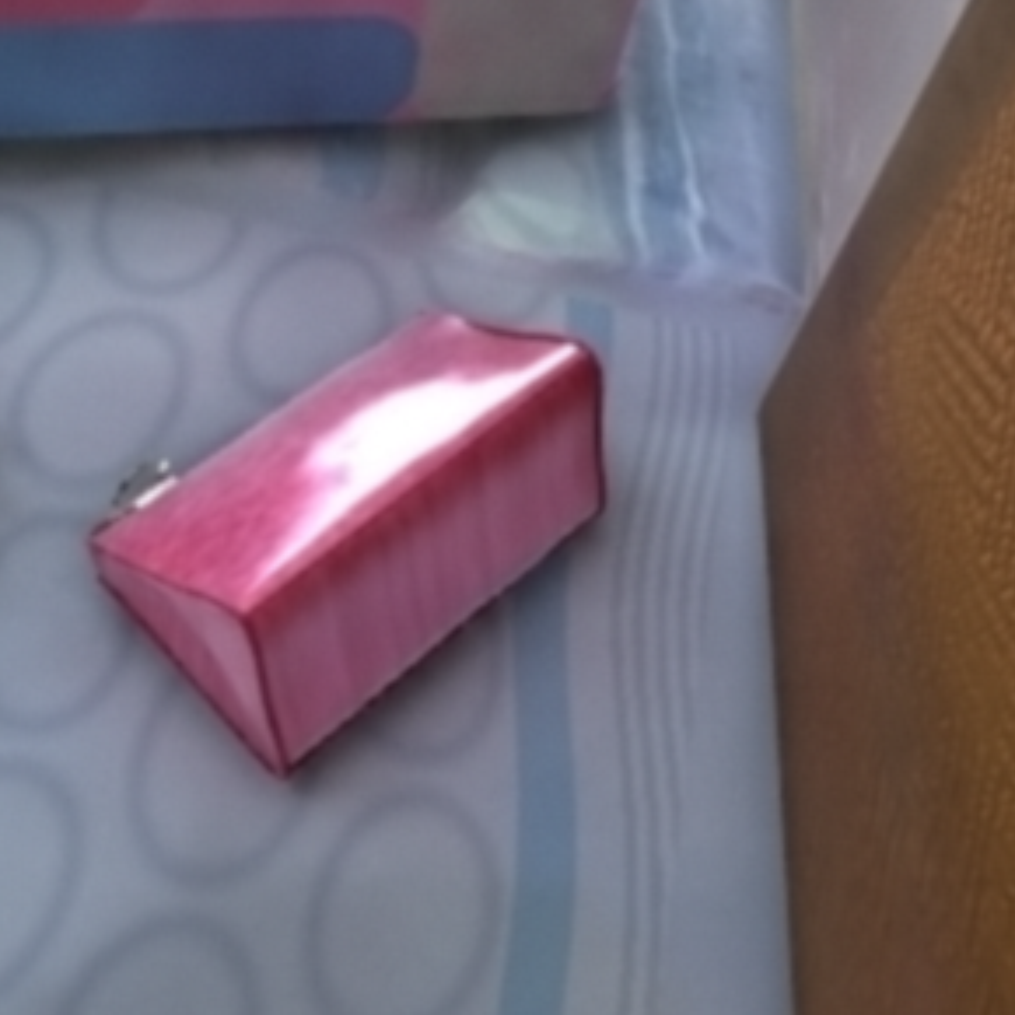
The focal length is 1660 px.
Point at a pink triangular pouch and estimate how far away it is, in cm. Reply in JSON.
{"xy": [390, 554], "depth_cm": 31.5}
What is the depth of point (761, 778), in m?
0.346
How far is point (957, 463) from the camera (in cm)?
27.2
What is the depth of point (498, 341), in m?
0.358
